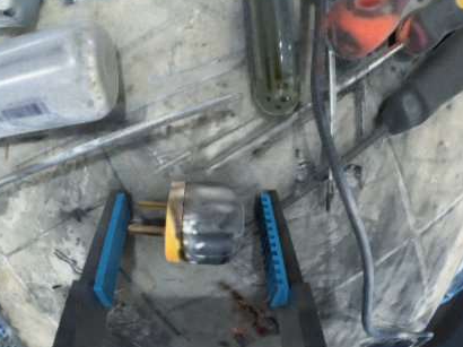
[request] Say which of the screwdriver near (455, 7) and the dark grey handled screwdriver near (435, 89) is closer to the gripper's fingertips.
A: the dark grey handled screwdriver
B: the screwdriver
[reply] A: the dark grey handled screwdriver
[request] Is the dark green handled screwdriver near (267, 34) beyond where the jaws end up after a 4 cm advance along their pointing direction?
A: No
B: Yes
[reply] A: No
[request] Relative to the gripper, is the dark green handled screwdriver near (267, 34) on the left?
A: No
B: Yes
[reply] A: No
